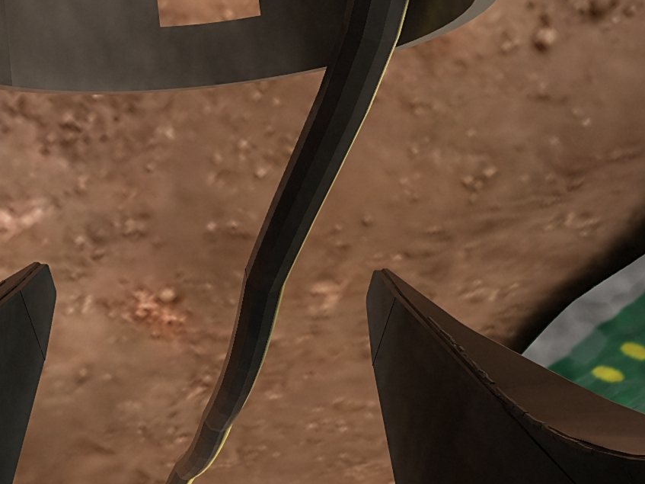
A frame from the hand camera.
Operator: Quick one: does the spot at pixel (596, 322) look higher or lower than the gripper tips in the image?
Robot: Lower
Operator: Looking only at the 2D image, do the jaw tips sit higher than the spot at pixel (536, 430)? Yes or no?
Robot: Yes
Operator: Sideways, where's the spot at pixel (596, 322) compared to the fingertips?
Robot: 14.7 cm right
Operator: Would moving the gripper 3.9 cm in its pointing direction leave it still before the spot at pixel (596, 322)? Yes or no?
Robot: Yes
